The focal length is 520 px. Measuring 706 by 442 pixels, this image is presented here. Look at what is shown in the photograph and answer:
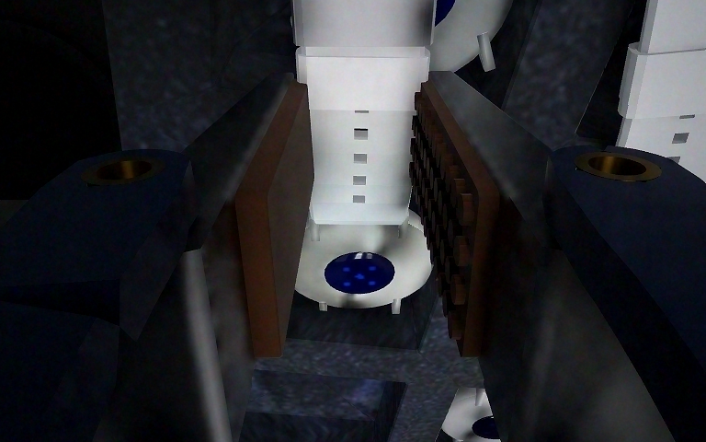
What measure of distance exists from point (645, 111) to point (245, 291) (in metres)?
0.085

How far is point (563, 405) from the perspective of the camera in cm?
4.3

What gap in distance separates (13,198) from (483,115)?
0.412 metres

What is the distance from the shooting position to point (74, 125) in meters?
0.468

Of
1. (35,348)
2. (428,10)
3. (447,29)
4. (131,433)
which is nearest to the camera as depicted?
(35,348)

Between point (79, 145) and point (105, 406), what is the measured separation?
0.512 metres

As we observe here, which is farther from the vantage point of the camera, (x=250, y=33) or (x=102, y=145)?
(x=102, y=145)

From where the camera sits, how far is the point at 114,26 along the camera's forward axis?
0.316ft

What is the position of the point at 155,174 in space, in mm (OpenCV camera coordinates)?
(-15, -3, 38)

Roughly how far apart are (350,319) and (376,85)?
8.9cm

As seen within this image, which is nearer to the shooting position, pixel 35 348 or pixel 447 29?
pixel 35 348

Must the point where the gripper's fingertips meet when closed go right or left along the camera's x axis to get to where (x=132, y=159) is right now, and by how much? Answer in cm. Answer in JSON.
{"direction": "left", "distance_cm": 1.9}

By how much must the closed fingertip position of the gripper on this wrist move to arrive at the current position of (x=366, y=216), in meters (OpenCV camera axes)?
(0.001, 0.016, 0.018)

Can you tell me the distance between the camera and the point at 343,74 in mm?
90

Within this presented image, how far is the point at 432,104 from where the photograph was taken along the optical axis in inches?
3.05

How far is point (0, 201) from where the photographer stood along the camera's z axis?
46 millimetres

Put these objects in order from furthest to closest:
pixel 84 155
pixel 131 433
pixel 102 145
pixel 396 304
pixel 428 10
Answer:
pixel 102 145
pixel 84 155
pixel 396 304
pixel 428 10
pixel 131 433

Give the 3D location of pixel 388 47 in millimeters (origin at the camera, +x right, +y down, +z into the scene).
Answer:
(6, -29, 88)

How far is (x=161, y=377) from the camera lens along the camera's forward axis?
42mm

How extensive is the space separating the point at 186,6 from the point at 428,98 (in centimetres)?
4.8

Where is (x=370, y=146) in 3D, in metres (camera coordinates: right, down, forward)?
(0.003, -0.014, 0.100)

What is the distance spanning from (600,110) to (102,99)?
0.508m

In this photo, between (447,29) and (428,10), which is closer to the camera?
(428,10)

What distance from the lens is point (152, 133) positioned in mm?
110

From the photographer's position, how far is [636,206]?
0.108 ft

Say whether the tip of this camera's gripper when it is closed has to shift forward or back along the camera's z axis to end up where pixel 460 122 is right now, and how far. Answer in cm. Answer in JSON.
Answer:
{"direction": "back", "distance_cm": 3.1}

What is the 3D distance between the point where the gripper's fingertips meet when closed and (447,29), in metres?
0.032
